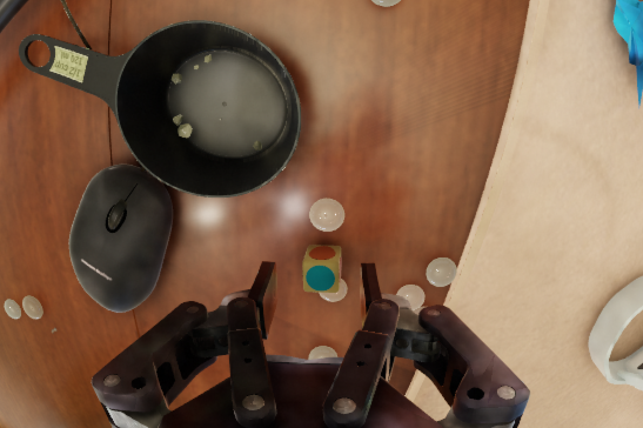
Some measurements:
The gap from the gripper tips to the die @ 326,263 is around 0.4 inches.
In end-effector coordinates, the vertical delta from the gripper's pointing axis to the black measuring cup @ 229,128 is 2.8 inches up.
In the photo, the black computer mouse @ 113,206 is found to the left of the gripper.
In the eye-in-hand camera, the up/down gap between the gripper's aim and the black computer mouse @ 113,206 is 1.3 inches up.
